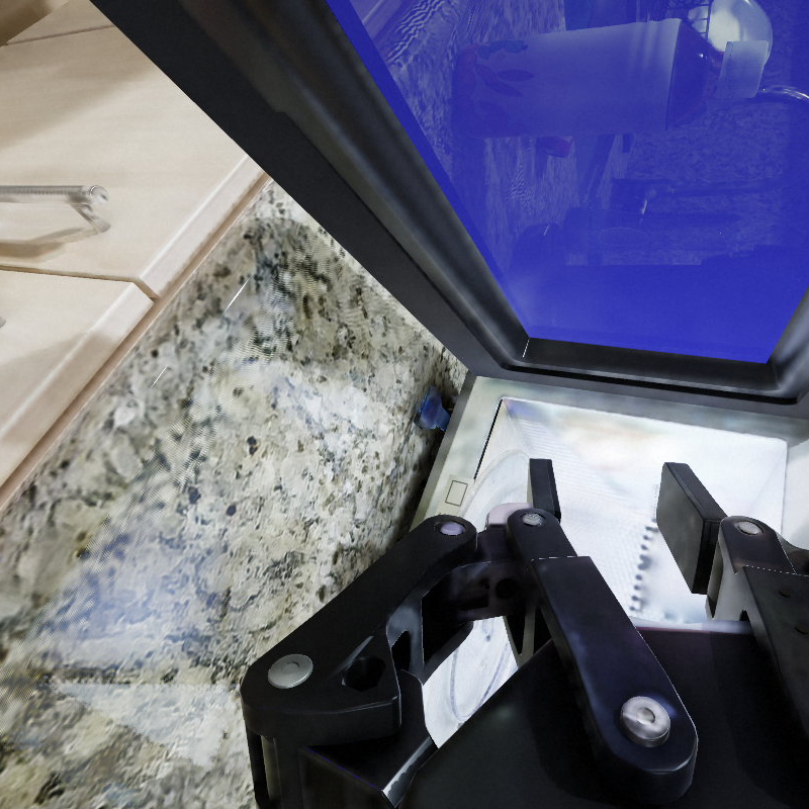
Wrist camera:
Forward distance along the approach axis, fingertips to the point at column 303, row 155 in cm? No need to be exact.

4

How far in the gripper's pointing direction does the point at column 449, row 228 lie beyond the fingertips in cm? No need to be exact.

10

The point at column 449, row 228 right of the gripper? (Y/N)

N

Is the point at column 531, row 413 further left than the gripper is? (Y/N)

Y

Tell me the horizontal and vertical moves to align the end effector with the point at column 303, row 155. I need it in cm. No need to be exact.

10 left; 10 up

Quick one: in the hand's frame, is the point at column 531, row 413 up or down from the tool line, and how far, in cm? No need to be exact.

6 down

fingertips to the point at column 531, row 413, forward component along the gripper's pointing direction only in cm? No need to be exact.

26

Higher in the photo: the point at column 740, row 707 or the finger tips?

the finger tips

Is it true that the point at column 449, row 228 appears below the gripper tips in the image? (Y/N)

N

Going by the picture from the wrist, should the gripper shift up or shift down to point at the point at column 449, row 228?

up

